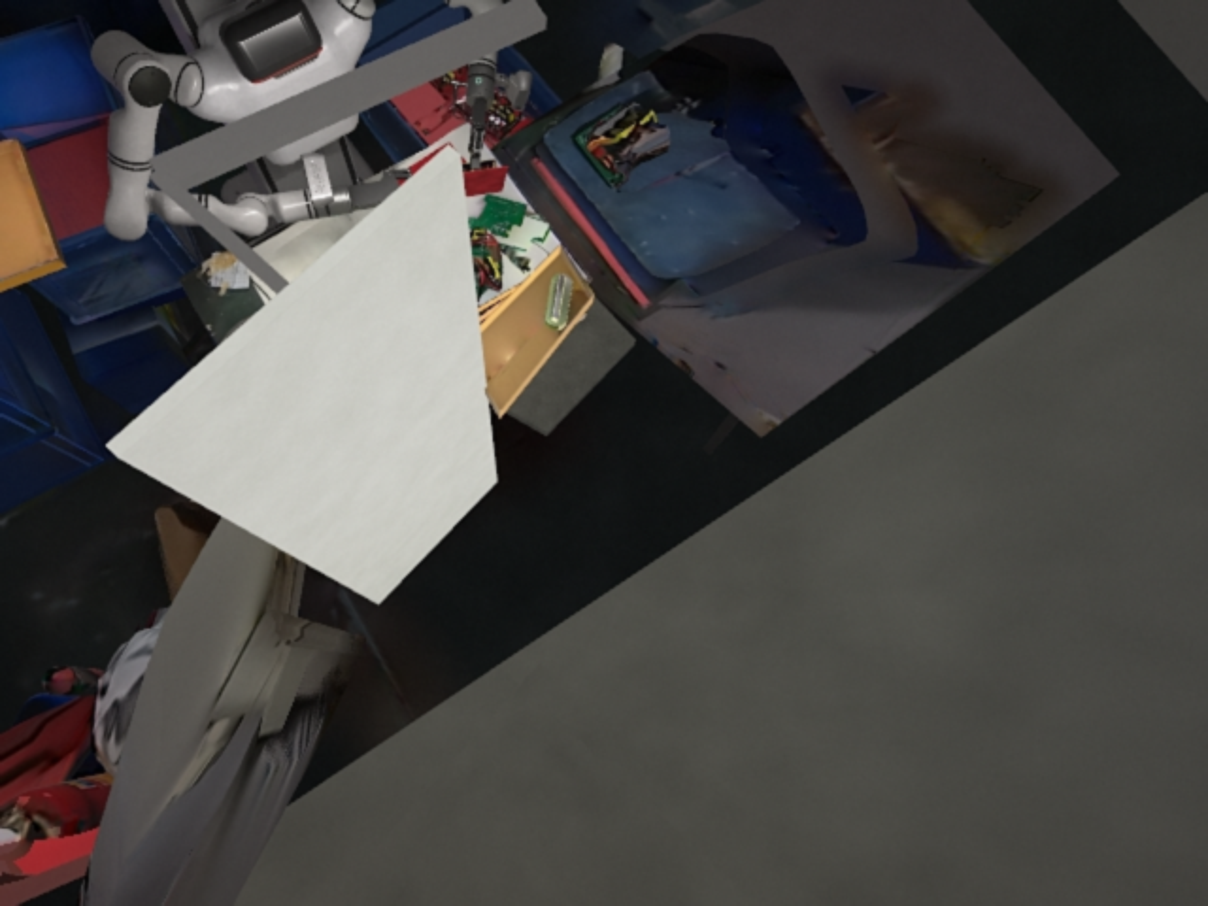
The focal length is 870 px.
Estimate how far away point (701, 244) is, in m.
2.028
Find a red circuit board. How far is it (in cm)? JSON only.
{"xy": [482, 176], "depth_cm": 174.9}
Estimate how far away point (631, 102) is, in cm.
202.8
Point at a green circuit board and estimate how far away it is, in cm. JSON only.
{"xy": [621, 148], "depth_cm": 201.3}
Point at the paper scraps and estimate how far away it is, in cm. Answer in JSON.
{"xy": [231, 270], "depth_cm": 187.3}
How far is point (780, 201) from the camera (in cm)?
206.7
